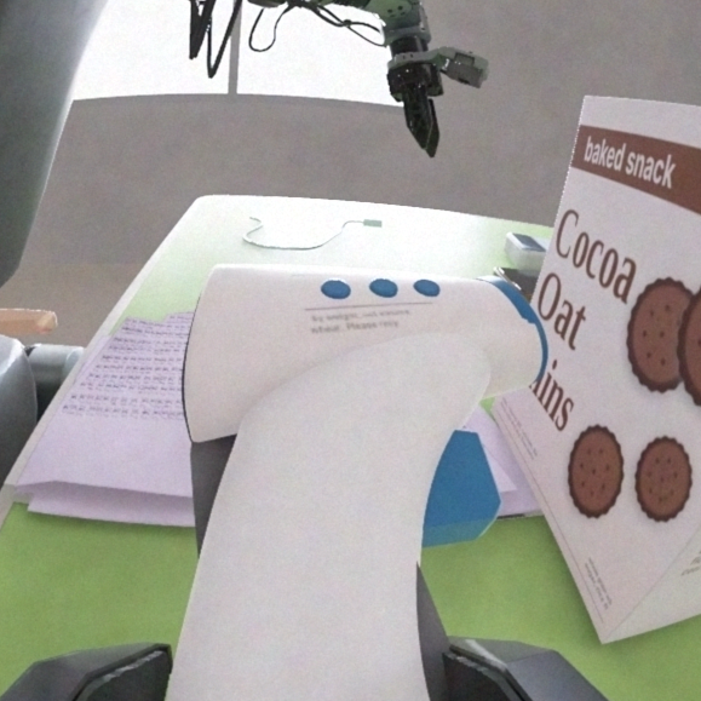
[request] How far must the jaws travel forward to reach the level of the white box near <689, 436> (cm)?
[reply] Around 3.6 centimeters to go.
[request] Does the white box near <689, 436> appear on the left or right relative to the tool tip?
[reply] My answer: right.
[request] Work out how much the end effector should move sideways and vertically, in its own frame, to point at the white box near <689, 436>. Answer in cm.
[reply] Go 11.5 centimeters right and 2.9 centimeters up.
